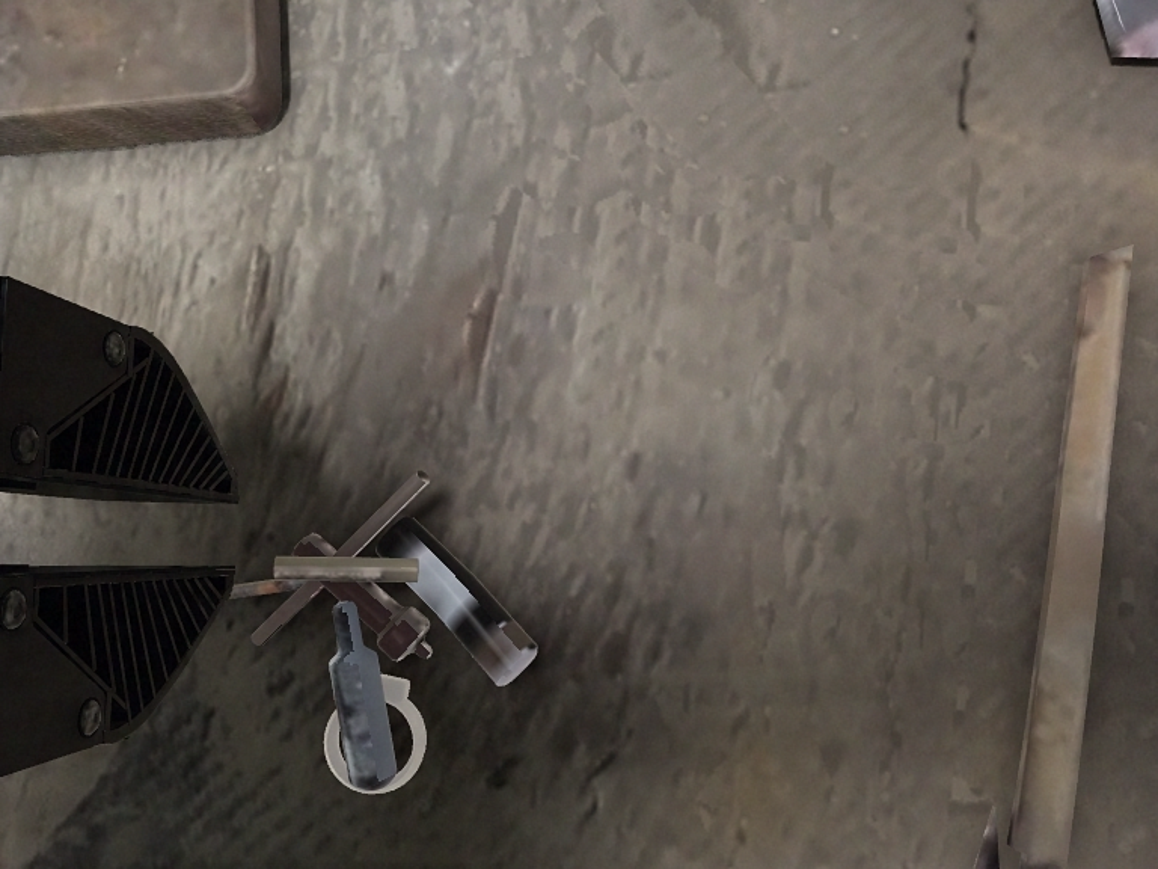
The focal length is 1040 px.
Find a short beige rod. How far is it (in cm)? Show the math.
Position in the image: (376, 565)
Edge pixels: (274, 568), (419, 570)
Size in the image = √((419 - 274)² + (570 - 568)²) = 145 px
Real size ≈ 2.9 cm
Depth = focal length × real size / size in the image = 1040 × 2.9 / 145 = 20.8 cm
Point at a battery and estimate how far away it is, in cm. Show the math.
Position in the image: (475, 611)
Edge pixels: (390, 526), (523, 671)
Size in the image = √((523 - 390)² + (671 - 526)²) = 197 px
Real size ≈ 4.1 cm
Depth = focal length × real size / size in the image = 1040 × 4.1 / 197 = 21.6 cm
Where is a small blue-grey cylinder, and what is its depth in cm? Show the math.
Position in the image: (370, 758)
Edge pixels: (342, 602), (375, 790)
Size in the image = √((375 - 342)² + (790 - 602)²) = 191 px
Real size ≈ 3.9 cm
Depth = focal length × real size / size in the image = 1040 × 3.9 / 191 = 21.2 cm
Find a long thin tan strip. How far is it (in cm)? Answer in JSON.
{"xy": [1092, 433], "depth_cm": 21.5}
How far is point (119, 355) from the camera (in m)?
0.149
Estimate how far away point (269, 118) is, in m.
0.239
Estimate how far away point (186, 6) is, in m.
0.226
